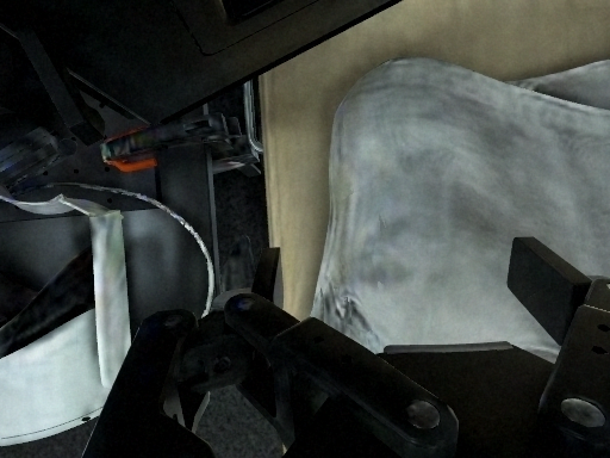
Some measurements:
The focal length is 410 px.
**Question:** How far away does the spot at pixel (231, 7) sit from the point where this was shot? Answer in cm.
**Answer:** About 13.9 cm.

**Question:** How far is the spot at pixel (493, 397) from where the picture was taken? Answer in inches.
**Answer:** Roughly 3.1 in from the viewpoint.

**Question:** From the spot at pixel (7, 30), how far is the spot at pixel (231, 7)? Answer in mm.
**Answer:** approx 67 mm

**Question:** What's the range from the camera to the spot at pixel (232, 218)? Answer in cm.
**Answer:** Depth: 109.1 cm.

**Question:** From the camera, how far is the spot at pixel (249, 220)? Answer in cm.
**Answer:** It's about 109.0 cm away.

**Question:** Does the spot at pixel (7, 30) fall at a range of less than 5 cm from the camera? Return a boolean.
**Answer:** false

